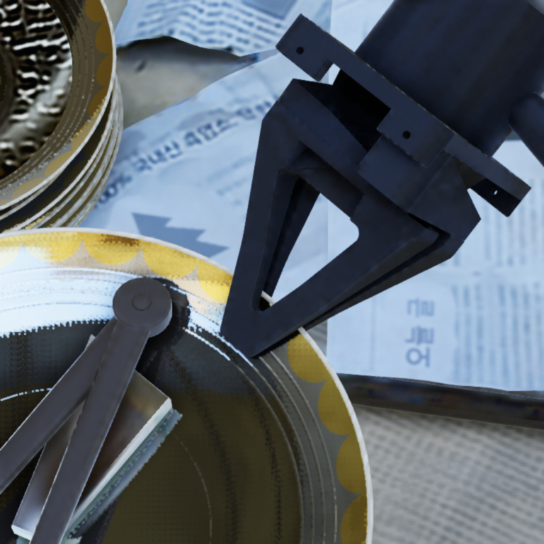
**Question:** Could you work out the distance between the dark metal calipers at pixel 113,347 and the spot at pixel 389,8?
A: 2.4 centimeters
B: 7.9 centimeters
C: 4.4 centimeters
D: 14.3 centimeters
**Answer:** D

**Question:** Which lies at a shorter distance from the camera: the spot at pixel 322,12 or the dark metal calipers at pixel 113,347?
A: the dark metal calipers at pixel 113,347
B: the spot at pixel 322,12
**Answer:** A

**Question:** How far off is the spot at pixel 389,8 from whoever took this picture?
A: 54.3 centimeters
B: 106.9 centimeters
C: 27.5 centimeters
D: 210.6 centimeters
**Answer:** A

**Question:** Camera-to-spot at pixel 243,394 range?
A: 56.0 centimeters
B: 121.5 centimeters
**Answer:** A

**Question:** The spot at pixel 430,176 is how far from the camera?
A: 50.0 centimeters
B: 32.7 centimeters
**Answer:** A

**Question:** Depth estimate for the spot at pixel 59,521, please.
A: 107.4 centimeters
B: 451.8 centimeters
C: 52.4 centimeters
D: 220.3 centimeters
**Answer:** C

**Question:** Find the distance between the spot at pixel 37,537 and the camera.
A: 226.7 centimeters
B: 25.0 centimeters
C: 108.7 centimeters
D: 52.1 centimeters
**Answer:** D

